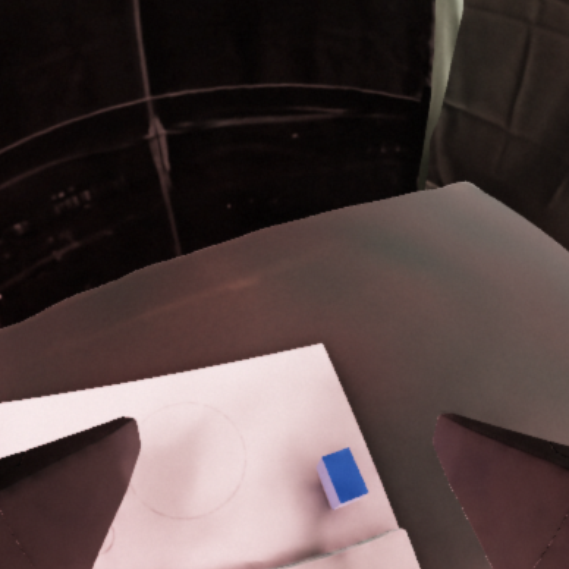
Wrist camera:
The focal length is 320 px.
**Find the distance between the blue block near <332, 475> and point <398, 396>. Tell me briefly.**
Taking depth into account, the blue block near <332, 475> and point <398, 396> are 7.8 centimetres apart.

**Compute the depth of point <267, 395> in camera coordinates. Tell me briefly.**
From the viewpoint of this photo, point <267, 395> is 15.9 centimetres away.

**What's the camera's distance to the blue block near <332, 475>? Tell me briefly.**
The blue block near <332, 475> is at a depth of 10.5 centimetres.

**camera to point <383, 229> distance pls
Tell me briefly.**
From the lens, point <383, 229> is about 29.3 centimetres away.

